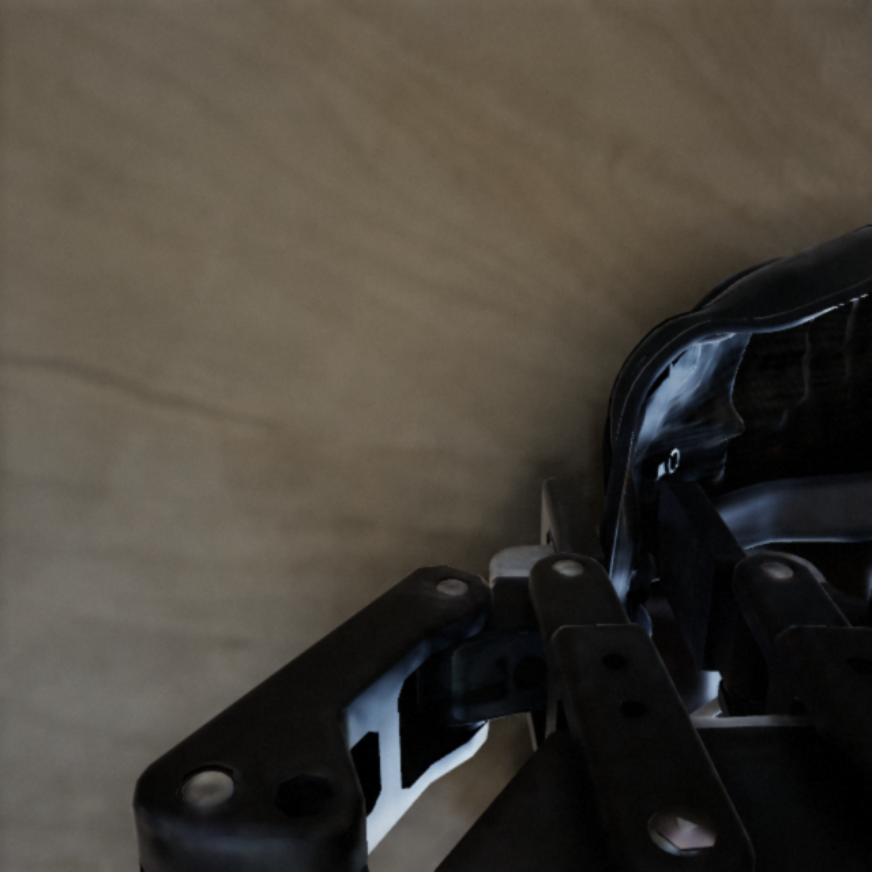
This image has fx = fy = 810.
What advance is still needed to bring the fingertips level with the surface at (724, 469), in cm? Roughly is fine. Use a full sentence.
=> The axial distance from the jaws to the surface at (724, 469) is 5 cm.
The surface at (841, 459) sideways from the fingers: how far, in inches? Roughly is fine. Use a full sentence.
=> The left/right displacement of the surface at (841, 459) relative to the tool tip is 3 in right.
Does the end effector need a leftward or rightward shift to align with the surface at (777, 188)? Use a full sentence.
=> The lateral correction needed for the surface at (777, 188) is to the right.
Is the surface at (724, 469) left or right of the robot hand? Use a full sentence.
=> To reach the surface at (724, 469), the hand has to go right.
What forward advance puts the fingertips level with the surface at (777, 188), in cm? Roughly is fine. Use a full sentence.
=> In the pointing direction, the distance still to close between the jaws and the surface at (777, 188) is 8 cm.
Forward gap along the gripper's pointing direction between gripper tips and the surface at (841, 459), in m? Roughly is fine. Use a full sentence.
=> To be level with the surface at (841, 459), the gripper must still advance 0.08 m.
